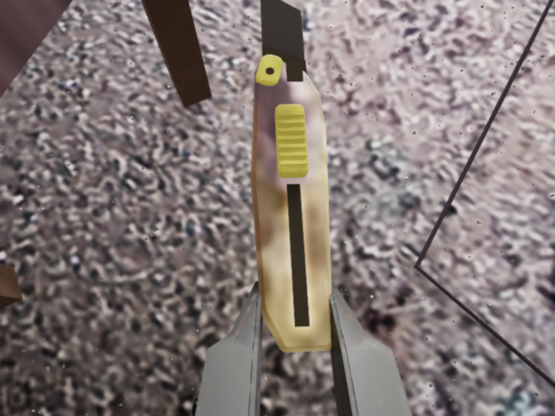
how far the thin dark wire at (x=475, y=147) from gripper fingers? ~297mm
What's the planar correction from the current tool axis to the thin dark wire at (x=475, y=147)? 175mm right, 45mm down
